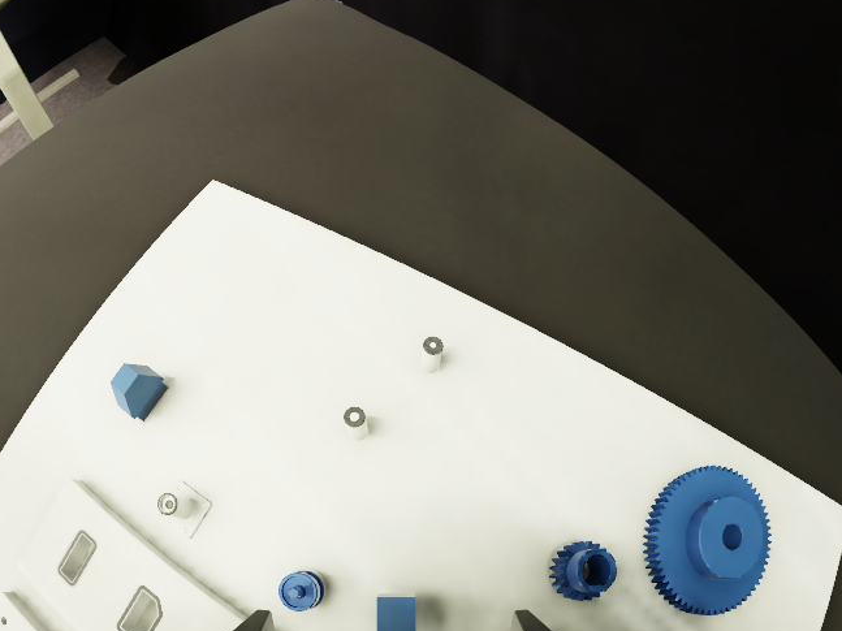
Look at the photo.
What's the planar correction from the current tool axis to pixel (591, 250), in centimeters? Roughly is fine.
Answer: 10 centimeters right and 11 centimeters up.
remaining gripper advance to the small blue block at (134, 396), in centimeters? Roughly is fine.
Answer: 6 centimeters.
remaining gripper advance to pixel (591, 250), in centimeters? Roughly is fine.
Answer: 13 centimeters.
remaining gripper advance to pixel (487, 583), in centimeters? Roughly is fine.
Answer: 4 centimeters.
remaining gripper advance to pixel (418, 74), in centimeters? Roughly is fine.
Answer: 22 centimeters.
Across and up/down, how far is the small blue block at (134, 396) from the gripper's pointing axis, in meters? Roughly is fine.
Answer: 0.10 meters left and 0.05 meters up.
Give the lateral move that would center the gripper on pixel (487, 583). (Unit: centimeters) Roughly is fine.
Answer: 3 centimeters right.
